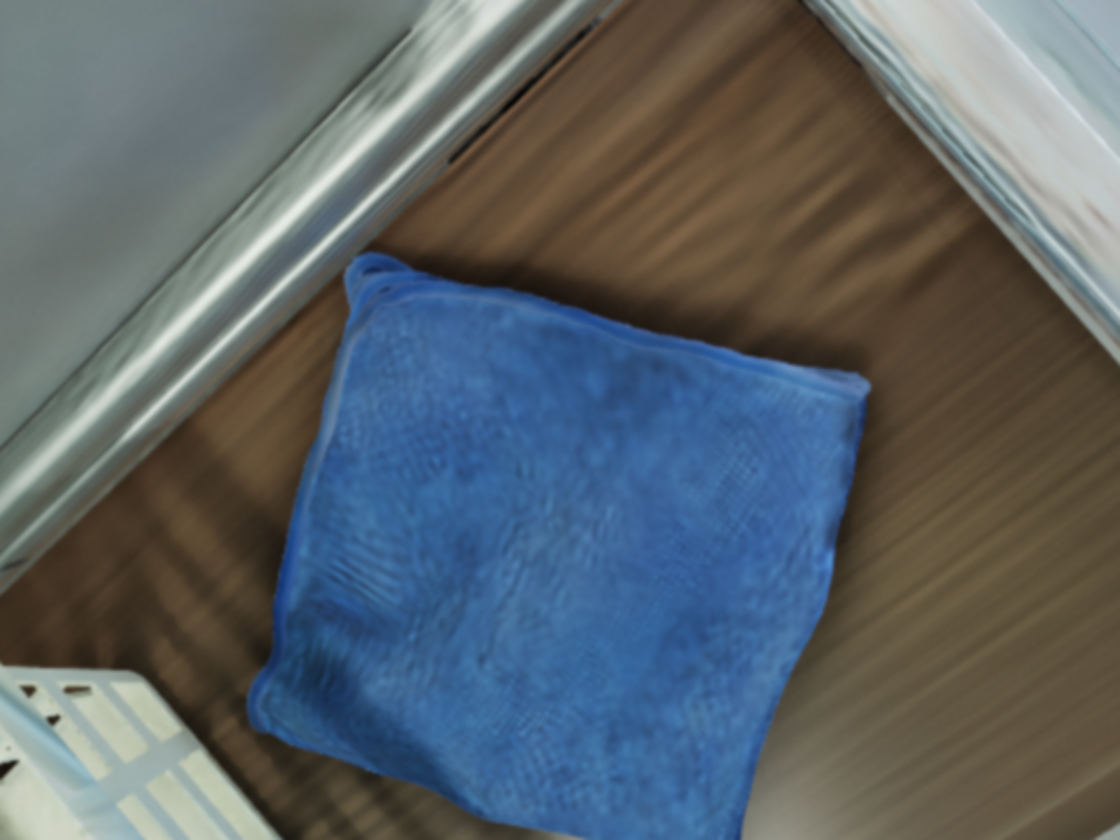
Q: Hey, how wide's the blue cloth seen at (589, 495)?
A: 0.101 meters
B: 0.187 meters
A: A
Q: depth of the blue cloth seen at (589, 495)
A: 0.249 meters
B: 0.131 meters
C: 0.068 meters
D: 0.036 meters
A: A
